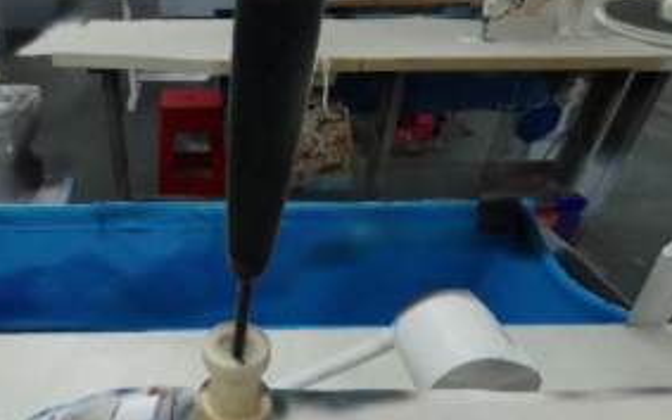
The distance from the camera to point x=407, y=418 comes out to 0.135 m.
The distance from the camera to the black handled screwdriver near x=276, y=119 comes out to 0.070 m.
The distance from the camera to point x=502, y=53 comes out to 1.707 m.
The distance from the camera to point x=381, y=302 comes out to 0.965 m.
